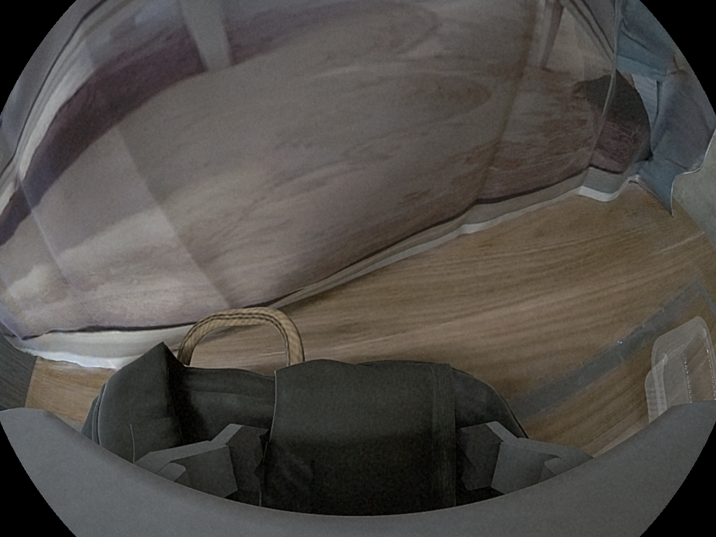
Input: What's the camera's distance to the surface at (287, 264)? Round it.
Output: 0.18 m
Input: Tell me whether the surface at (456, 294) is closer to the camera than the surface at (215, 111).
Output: no
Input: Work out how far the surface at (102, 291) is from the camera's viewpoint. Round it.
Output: 0.19 m
